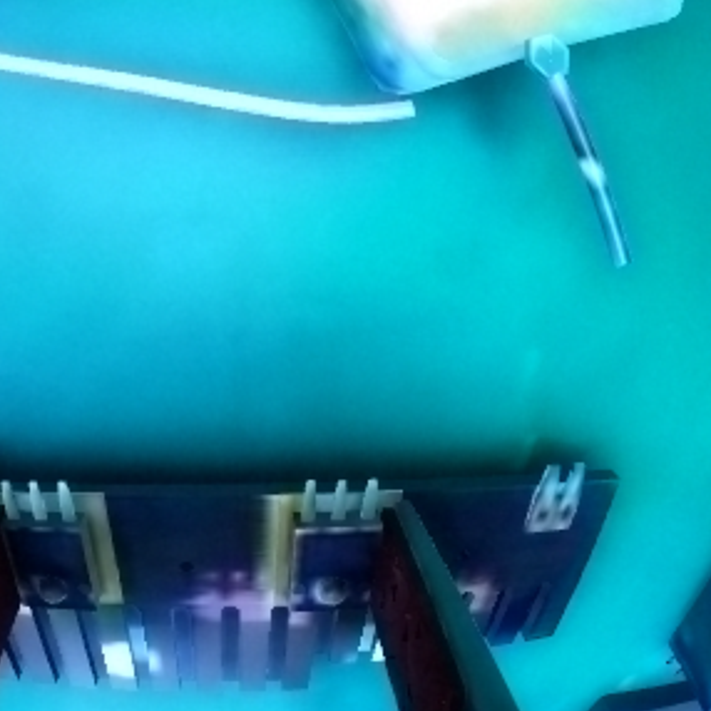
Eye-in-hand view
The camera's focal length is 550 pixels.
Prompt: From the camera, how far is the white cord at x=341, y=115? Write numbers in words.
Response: eight centimetres

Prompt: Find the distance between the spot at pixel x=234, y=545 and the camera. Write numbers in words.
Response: ten centimetres

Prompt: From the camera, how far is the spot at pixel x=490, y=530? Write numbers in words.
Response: eleven centimetres

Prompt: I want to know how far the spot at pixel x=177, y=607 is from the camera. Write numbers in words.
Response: ten centimetres

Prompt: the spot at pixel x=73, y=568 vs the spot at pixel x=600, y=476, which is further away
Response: the spot at pixel x=600, y=476

